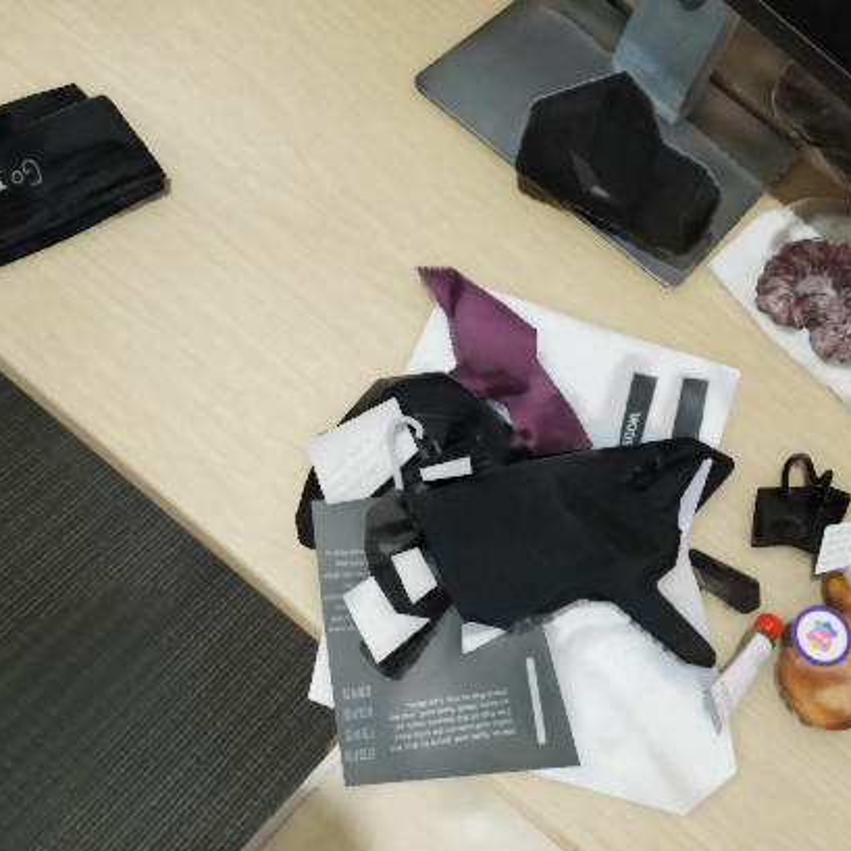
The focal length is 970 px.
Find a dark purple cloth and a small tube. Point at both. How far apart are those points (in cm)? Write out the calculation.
Dark purple cloth: at (544, 410), depth ≈ 59.8 cm
Small tube: at (758, 652), depth ≈ 57.5 cm
Difference across the image ≈ 19.3 cm
Depth difference = 59.8 − 57.5 = 2.3 cm
Distance = √(difference across the image² + depth difference²) = √(19.3² + 2.3²) = 19.4 cm
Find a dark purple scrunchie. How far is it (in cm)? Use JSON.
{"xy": [795, 259], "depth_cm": 71.9}
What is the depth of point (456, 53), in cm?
73.5
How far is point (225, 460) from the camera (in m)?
0.562
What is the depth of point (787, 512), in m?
0.633
